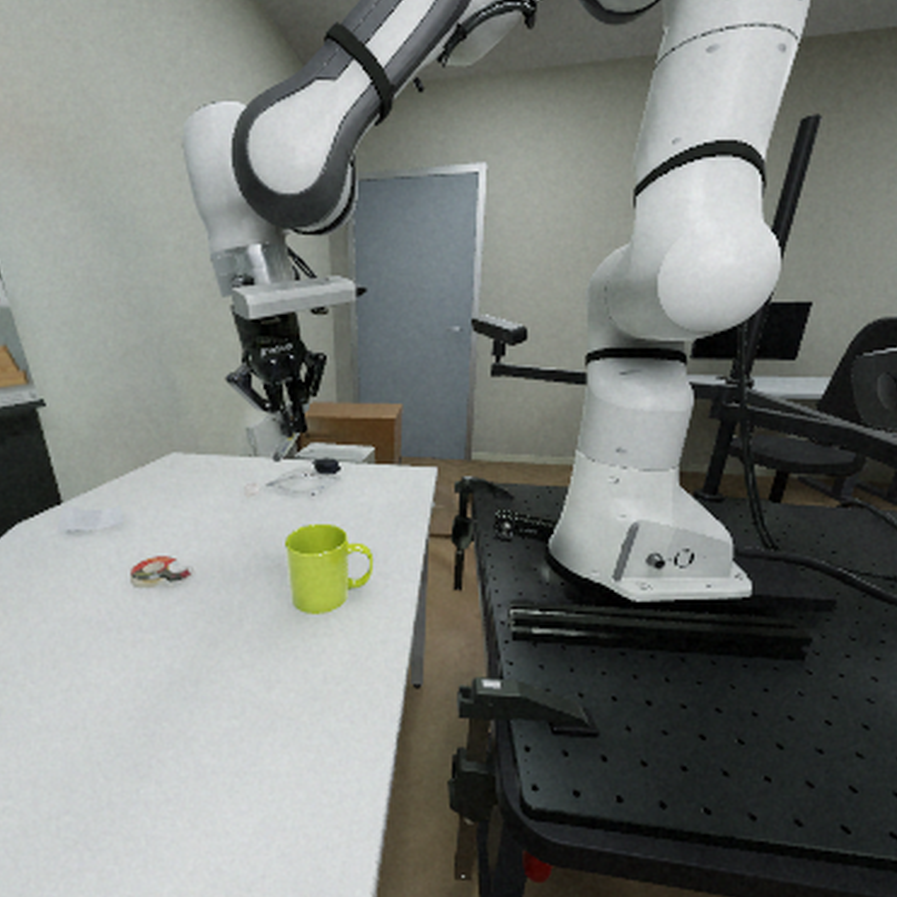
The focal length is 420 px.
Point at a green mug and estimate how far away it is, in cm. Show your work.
Position in the image: (320, 545)
Opposite edges: (328, 525), (328, 611)
Size in the image = 611 − 525 = 86 px
True size ≈ 12.0 cm
Depth = focal length × true size / size in the image = 420 × 12.0 / 86 = 58.6 cm
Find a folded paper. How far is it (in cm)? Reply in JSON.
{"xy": [97, 521], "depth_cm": 79.9}
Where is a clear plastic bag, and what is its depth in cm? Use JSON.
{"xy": [317, 482], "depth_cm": 98.7}
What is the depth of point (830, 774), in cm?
32.4
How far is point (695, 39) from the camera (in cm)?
36.2
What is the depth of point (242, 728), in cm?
41.0
